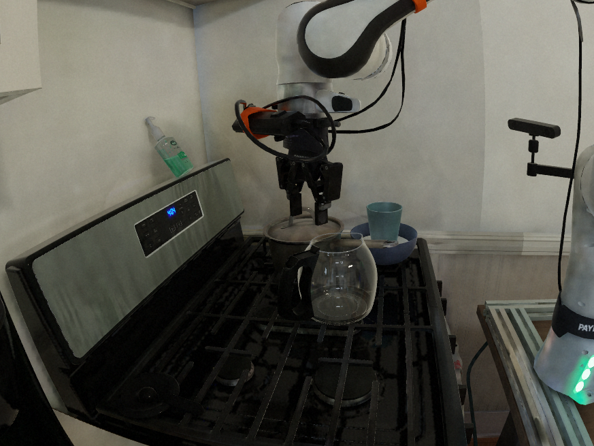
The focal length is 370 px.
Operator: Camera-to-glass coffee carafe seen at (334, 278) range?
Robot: About 630mm
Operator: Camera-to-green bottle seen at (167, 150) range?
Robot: About 850mm
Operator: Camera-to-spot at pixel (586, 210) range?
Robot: About 451mm
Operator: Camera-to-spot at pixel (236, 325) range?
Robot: About 797mm
